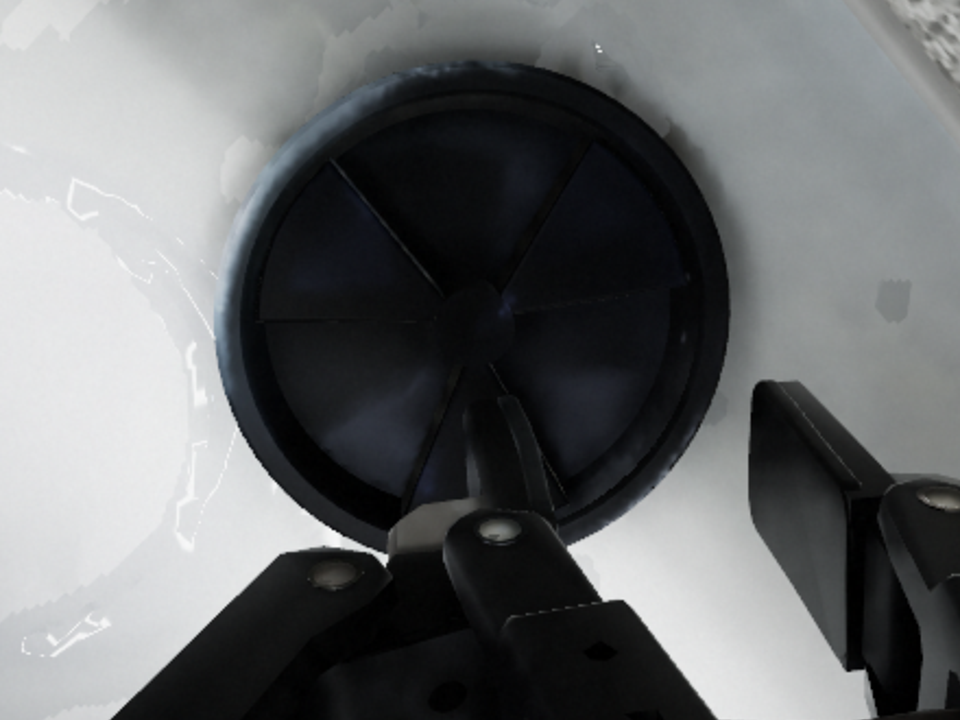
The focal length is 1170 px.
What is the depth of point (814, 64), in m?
0.205
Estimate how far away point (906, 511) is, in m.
0.119
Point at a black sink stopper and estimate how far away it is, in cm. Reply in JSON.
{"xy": [406, 234], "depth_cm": 20.6}
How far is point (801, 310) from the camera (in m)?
0.216
